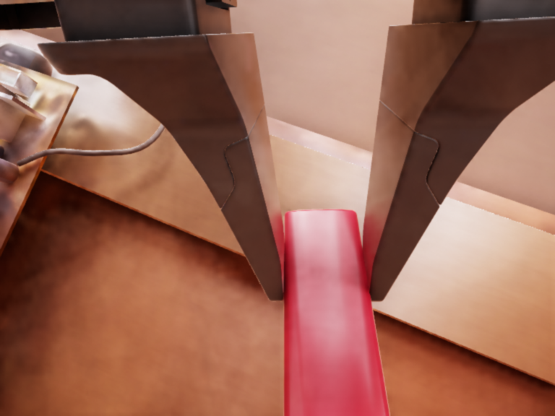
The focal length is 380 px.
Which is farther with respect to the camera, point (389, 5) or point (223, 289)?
point (389, 5)

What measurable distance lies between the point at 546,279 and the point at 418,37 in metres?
0.103

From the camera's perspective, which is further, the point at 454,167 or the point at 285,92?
the point at 285,92

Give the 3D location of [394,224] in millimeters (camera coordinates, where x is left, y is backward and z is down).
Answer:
(-27, -87, 4)

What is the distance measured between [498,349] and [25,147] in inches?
7.32

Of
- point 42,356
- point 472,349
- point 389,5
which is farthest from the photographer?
point 389,5

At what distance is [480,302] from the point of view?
0.132 m

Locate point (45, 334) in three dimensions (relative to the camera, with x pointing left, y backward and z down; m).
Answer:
(0.094, -0.153, 0.051)

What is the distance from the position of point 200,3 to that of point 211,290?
4.31 inches

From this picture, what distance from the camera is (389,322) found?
0.141m

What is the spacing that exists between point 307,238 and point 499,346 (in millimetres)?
79

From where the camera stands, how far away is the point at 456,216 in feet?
0.453

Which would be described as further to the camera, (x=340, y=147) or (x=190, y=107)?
(x=340, y=147)

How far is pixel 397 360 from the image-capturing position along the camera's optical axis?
138 millimetres

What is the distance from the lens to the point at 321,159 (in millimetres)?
147

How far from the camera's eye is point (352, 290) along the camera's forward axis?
0.101 meters

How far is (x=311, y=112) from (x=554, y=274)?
0.364 feet

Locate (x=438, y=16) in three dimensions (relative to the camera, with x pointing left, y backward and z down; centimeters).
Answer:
(-3.3, -7.7, -3.9)

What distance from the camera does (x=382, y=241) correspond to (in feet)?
0.297

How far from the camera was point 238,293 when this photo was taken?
0.148 metres

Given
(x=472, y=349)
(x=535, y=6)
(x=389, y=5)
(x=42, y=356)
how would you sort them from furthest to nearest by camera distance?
1. (x=389, y=5)
2. (x=42, y=356)
3. (x=472, y=349)
4. (x=535, y=6)

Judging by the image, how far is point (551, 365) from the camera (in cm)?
12.7

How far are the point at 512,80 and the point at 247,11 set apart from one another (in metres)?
0.150
